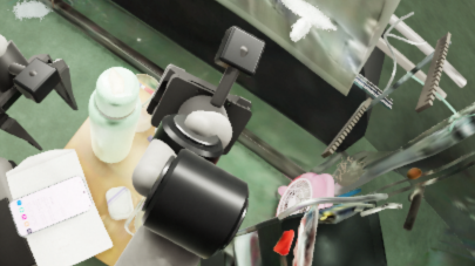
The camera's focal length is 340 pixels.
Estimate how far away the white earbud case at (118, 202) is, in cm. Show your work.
Physical size ≈ 6.1 cm
Edge pixels: (116, 187), (122, 219)
Apparent size = √((122 − 116)² + (219 − 187)²) = 33 px
Depth = focal length × physical size / apparent size = 340 × 6.1 / 33 = 62.8 cm
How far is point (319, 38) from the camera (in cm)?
61.0
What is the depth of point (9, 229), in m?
0.77
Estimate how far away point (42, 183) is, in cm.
59.5
